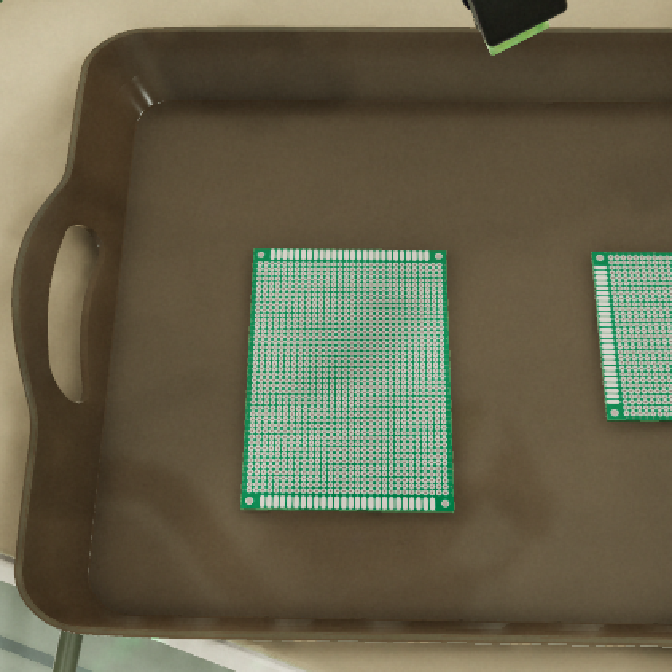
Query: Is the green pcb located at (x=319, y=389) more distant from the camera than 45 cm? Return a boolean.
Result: true
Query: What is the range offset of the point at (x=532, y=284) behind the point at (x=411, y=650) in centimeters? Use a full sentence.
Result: The point at (x=532, y=284) is farther from the camera than the point at (x=411, y=650) by 8.2 cm.
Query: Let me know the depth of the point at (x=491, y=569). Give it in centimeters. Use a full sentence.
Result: From where the picture was taken, the point at (x=491, y=569) is about 54.9 cm away.
